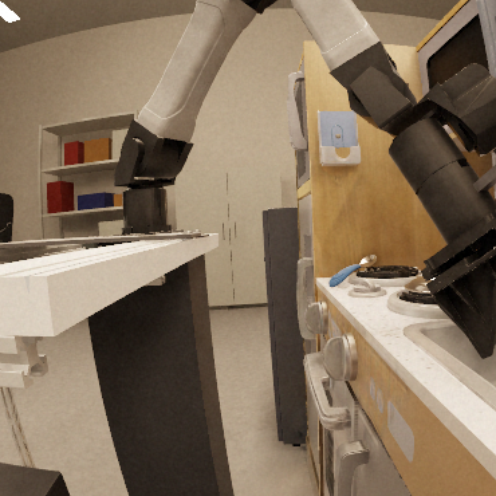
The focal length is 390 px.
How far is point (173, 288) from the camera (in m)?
0.445
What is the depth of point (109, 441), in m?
1.150
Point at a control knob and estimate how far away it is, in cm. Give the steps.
Position in the image: (333, 362)
Endpoints: (336, 336), (336, 380)
Size in pixels = 380 - 336 = 44 px
True size ~ 5.1 cm
Distance from the camera = focal length * true size / size in pixels = 390 * 5.1 / 44 = 45.2 cm
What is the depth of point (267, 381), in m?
1.724
